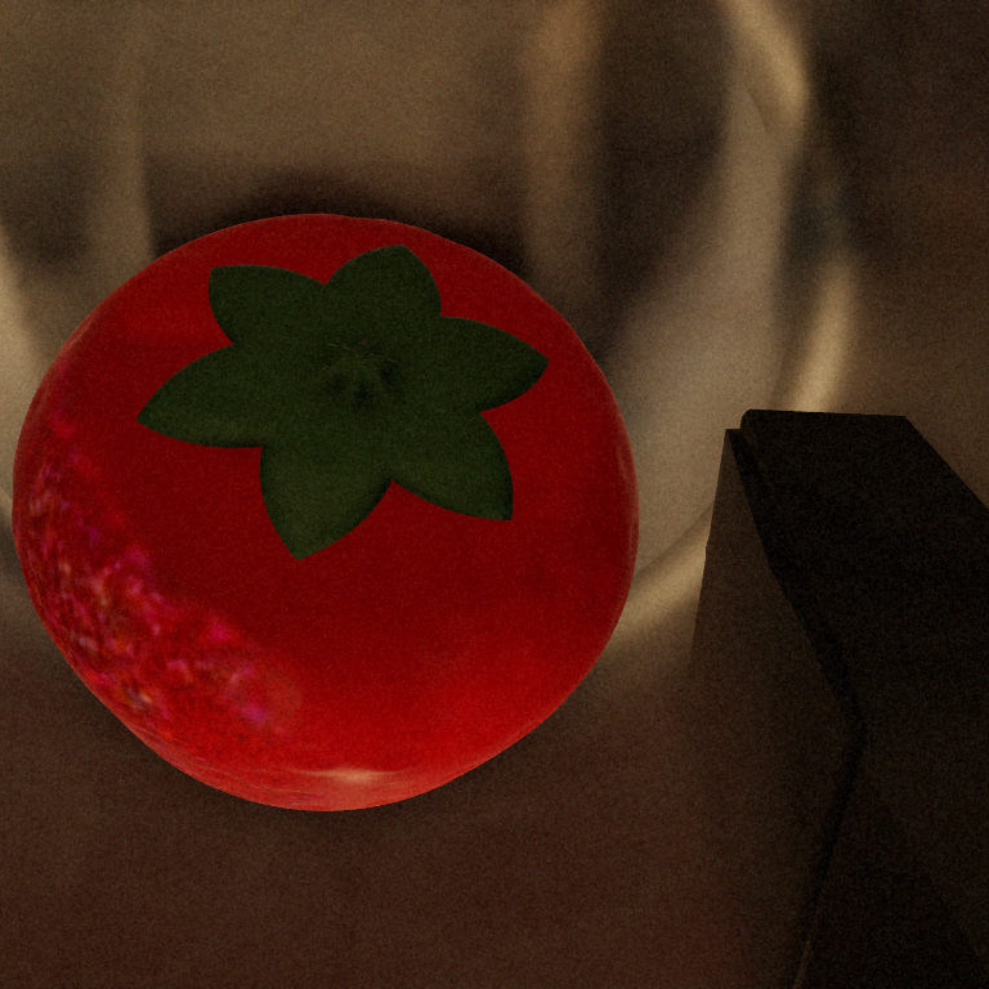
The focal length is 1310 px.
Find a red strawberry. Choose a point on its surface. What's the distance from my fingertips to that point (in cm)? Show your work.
Where the fingertips would meet: at (329, 561), depth ≈ 9.1 cm
Red strawberry: at (244, 535), depth ≈ 7.4 cm
Forward = object depth − fingertip depth = 7.4 − 9.1 = -1.7 cm
Right of the fingertips ≈ -0.3 cm
Down from the fingertips ≈ -0.2 cm
Total distance = √(forward² + right² + down²) = √((-1.7)² + (-0.3)² + (-0.2)²) = 1.7 cm
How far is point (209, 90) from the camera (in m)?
0.097
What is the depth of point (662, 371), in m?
0.111
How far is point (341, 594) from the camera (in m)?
0.074
